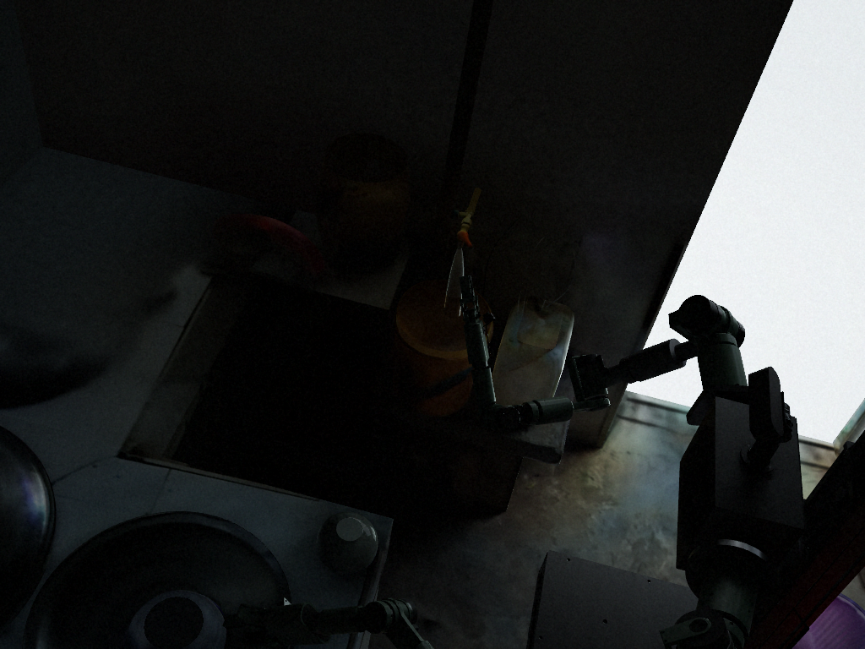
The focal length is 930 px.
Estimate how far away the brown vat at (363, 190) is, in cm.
265.6
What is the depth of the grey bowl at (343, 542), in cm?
205.5
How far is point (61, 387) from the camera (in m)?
2.305
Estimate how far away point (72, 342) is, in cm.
240.9
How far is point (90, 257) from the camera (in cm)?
263.7
